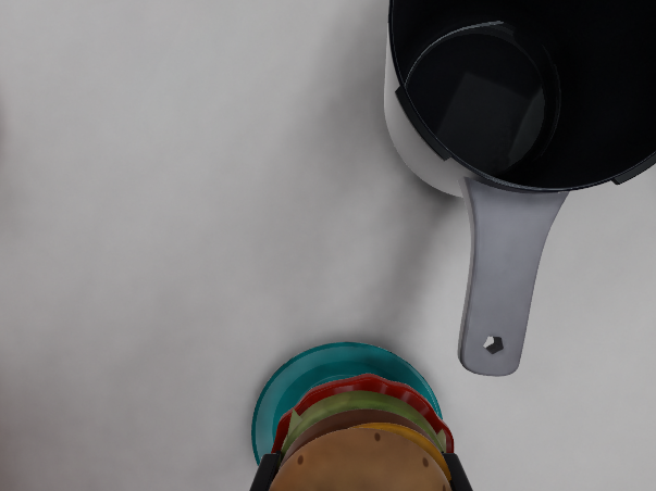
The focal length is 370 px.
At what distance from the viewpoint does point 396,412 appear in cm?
14.2

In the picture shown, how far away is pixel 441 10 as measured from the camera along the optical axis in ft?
0.628

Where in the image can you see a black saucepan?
(492, 106)

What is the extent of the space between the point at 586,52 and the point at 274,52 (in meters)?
0.164

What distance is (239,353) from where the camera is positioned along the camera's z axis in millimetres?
215

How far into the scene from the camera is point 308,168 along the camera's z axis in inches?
8.34

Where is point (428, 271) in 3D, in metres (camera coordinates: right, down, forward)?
(0.058, 0.014, 0.208)

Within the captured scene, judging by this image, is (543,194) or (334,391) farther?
(334,391)

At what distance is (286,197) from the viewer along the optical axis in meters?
0.213

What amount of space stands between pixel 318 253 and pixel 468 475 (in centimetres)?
15.4

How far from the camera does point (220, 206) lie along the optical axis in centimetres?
21.5

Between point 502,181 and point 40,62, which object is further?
point 40,62

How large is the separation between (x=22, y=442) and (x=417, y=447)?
0.230m

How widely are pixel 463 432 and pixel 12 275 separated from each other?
0.891ft

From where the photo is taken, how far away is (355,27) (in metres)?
0.209

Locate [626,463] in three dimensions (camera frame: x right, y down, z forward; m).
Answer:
(0.173, 0.126, 0.202)

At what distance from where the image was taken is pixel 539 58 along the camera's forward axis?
0.198 metres

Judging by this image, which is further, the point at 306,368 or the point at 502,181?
the point at 306,368
